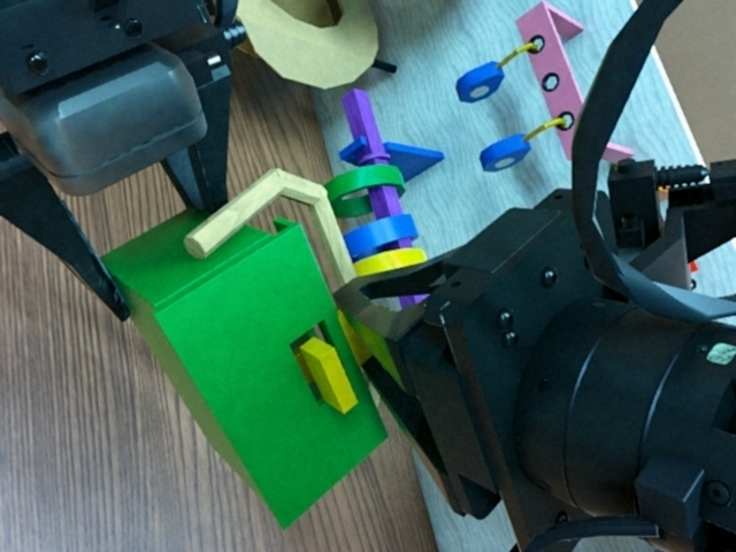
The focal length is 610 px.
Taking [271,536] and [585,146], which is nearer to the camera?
[585,146]

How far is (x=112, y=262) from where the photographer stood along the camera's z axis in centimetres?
23.3

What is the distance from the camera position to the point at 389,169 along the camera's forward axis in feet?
1.37

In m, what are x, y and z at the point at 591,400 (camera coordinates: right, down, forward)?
(0.052, 0.029, 0.141)

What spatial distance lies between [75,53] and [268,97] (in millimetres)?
421

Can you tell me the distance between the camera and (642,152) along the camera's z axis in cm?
37.7

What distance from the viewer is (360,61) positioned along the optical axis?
47.2cm

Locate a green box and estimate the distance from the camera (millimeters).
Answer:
(298,403), 228 millimeters

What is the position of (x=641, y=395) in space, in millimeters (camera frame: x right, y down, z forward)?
(60, 26, 134)

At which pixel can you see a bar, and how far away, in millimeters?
(361, 109), 429 millimeters

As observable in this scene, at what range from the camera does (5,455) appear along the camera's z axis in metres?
0.31

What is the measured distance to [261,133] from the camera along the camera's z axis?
0.52 meters

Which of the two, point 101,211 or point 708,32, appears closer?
point 101,211

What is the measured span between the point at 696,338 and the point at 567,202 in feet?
0.16

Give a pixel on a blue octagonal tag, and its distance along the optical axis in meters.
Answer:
(480,82), 0.380 meters

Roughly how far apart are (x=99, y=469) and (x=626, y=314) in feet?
1.00

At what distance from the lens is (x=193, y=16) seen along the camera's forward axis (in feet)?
0.51

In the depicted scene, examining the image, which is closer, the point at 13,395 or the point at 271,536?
the point at 13,395

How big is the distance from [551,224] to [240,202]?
0.11m

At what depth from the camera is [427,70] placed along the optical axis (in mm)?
490
